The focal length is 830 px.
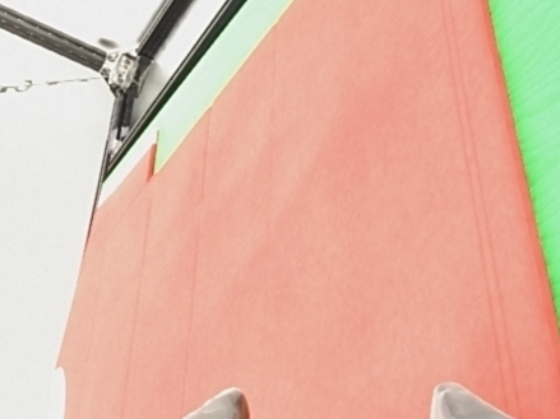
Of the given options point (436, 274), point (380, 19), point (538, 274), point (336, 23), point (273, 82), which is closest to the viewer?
point (538, 274)

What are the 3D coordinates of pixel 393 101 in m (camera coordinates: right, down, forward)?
(0.042, -0.040, 0.306)

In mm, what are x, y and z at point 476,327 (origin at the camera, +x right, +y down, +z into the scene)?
(53, 32, 223)

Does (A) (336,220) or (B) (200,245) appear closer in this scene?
(A) (336,220)

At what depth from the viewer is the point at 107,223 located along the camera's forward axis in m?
0.612

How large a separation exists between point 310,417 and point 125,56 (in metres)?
0.788

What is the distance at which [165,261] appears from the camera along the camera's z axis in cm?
47.0

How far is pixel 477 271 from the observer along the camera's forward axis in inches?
9.09

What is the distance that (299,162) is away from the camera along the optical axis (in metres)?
0.361

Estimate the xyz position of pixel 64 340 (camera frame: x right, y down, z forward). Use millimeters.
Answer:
(-152, 92, 601)

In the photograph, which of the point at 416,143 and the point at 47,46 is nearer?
the point at 416,143

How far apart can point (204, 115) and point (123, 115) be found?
0.540 m

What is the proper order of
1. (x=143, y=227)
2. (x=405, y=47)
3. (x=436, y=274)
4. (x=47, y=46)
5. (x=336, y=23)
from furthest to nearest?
(x=47, y=46) > (x=143, y=227) > (x=336, y=23) > (x=405, y=47) > (x=436, y=274)

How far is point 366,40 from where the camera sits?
34.4cm

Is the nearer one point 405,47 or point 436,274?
point 436,274

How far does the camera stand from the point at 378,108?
315 mm

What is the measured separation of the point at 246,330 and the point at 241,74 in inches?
6.88

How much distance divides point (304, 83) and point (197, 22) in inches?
21.50

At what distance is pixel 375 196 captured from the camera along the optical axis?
0.294 meters

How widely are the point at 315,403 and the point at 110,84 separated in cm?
81.0

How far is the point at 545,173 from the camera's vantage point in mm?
227

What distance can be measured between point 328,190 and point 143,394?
0.547 feet

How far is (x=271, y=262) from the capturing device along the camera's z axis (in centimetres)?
35.0
